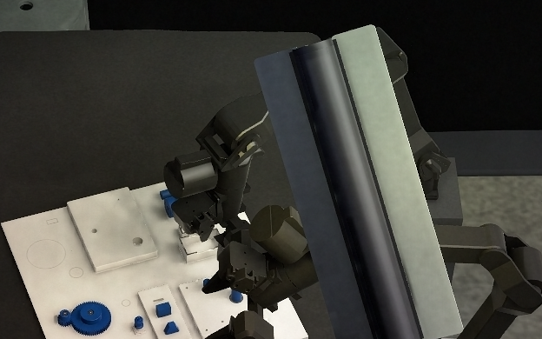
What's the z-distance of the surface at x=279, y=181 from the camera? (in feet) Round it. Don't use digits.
ten feet
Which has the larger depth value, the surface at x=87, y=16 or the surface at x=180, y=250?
the surface at x=87, y=16
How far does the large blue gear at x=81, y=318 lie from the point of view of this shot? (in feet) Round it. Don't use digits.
ten feet
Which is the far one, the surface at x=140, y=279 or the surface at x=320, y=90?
the surface at x=140, y=279
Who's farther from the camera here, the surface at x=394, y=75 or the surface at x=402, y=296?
the surface at x=394, y=75
